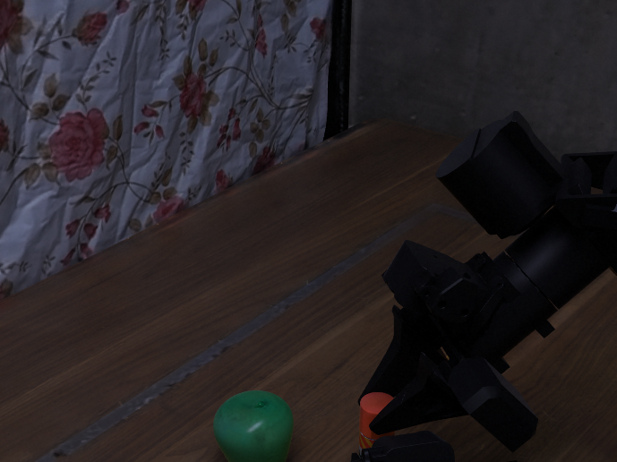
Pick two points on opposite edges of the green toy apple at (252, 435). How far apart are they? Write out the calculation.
Physical size ≈ 6.8 cm
Edges: (222, 451), (292, 416)
Apparent size = √((292 − 222)² + (451 − 416)²) = 78 px
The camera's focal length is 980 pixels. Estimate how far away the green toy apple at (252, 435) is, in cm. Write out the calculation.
Distance = focal length × physical size / apparent size = 980 × 6.8 / 78 = 85.4 cm
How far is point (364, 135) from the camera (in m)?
1.536
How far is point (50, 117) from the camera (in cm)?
111.5
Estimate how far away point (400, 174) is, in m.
1.411
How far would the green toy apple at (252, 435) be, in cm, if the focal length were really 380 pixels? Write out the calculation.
Distance = focal length × physical size / apparent size = 380 × 6.8 / 78 = 33.1 cm
